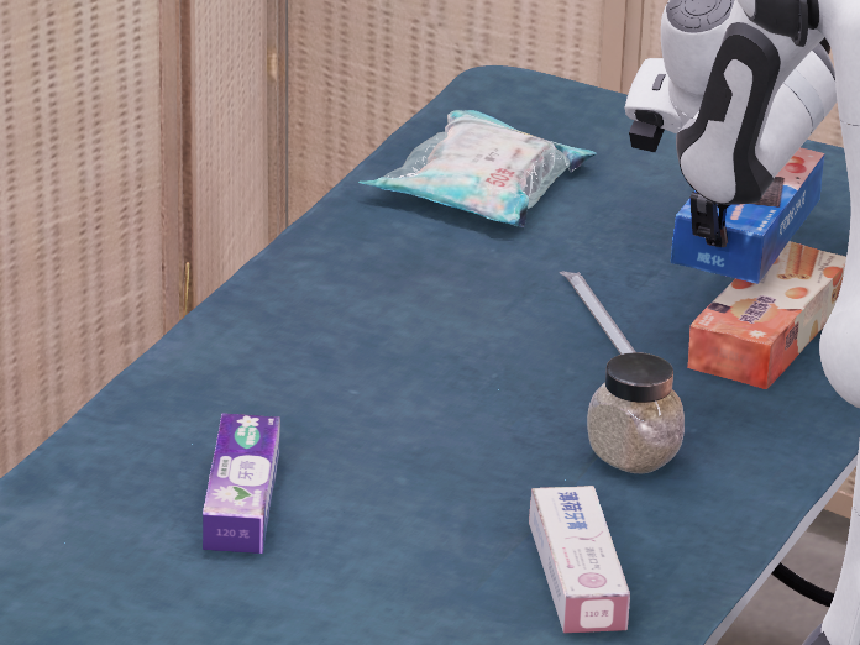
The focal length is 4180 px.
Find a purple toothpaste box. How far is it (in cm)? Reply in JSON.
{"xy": [239, 519], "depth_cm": 387.8}
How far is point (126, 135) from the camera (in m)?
4.820
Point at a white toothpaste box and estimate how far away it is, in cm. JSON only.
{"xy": [580, 535], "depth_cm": 389.7}
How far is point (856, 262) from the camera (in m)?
3.612
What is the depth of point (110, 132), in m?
4.798
